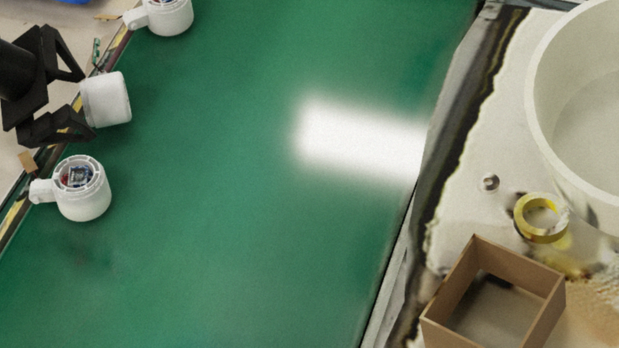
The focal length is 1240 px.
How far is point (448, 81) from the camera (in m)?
1.389
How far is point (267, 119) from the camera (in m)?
1.397
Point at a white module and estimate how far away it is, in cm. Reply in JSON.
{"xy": [110, 108], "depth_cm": 137.8}
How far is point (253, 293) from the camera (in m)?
1.241
